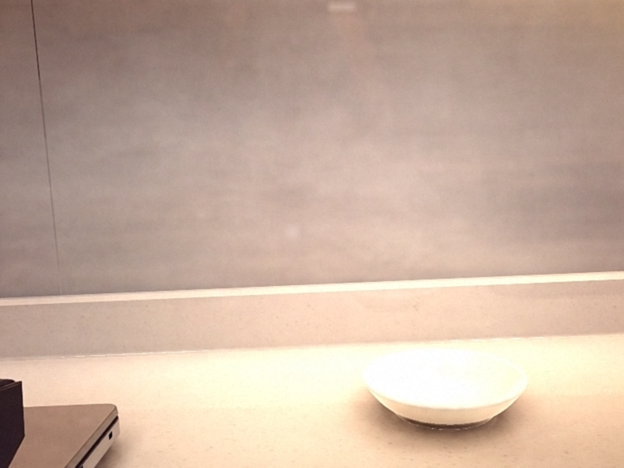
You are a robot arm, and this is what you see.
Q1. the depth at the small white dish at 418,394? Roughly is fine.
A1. Roughly 38 cm.

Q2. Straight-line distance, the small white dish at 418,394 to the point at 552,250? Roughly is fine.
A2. Roughly 21 cm.

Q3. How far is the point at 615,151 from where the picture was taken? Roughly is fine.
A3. Roughly 49 cm.

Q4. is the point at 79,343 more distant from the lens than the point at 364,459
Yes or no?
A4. Yes.

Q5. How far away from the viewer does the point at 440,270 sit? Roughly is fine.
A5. Roughly 51 cm.

